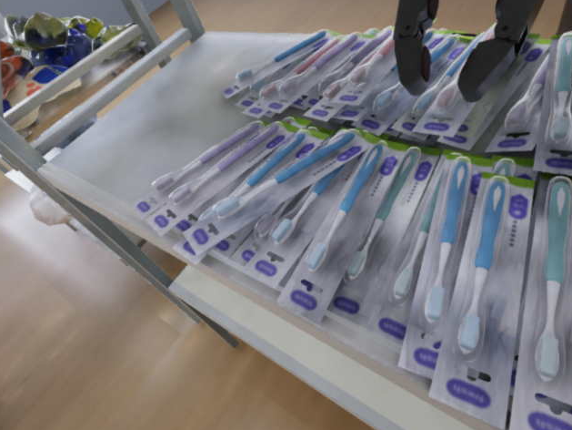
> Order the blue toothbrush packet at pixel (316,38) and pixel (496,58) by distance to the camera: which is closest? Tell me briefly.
pixel (496,58)
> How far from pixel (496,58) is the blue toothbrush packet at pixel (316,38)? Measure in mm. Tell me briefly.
approx 380 mm
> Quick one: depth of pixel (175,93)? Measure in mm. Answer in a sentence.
It's about 715 mm away.
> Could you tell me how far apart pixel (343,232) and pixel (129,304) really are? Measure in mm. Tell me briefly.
About 1599 mm, straight-line.
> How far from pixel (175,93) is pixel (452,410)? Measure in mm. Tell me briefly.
roughly 681 mm
